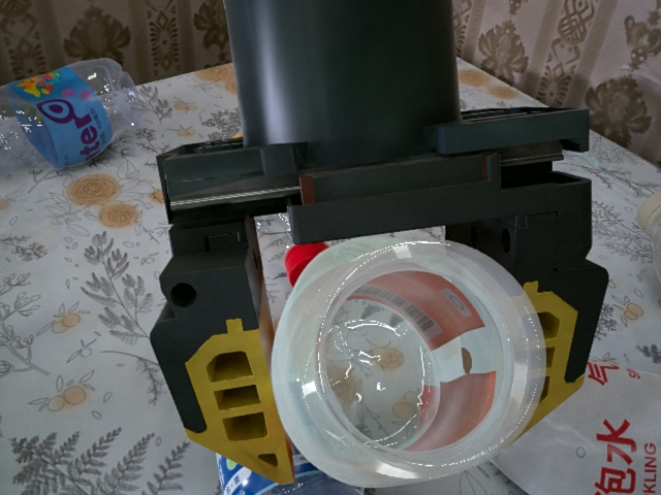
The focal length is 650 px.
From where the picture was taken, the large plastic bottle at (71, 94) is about 20.3 in away.
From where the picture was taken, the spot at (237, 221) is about 6.7 in away.
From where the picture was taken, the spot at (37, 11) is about 23.8 in away.
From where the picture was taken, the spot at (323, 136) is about 5.8 in away.
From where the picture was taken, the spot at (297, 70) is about 5.7 in away.
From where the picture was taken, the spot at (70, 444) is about 13.2 in away.
